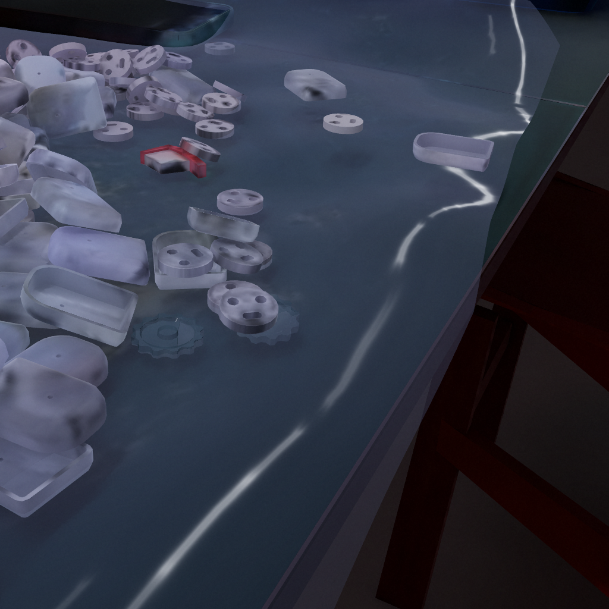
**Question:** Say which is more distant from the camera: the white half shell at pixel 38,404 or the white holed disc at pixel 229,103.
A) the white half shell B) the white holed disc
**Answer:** B

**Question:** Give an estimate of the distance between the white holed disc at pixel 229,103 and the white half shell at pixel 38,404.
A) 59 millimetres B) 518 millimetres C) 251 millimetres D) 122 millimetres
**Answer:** C

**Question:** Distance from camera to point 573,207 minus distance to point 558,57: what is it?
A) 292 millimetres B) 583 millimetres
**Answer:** B

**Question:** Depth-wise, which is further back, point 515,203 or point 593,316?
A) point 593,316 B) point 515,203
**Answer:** A

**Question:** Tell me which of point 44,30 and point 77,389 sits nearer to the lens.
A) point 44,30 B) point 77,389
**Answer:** B

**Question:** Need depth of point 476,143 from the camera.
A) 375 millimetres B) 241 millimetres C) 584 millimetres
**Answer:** A

